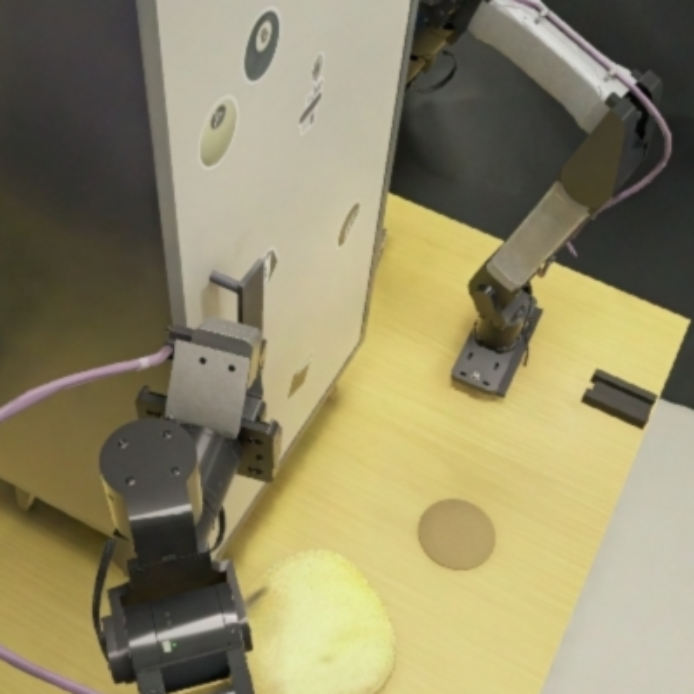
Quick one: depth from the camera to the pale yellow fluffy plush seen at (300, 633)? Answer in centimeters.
~96.9 centimetres.

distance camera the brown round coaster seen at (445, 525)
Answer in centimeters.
~119.3 centimetres.

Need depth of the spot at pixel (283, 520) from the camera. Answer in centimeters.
~118.2 centimetres.

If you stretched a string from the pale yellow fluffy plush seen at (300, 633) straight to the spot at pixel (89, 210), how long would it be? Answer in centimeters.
~55.7 centimetres.

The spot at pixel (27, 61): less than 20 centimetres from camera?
No.

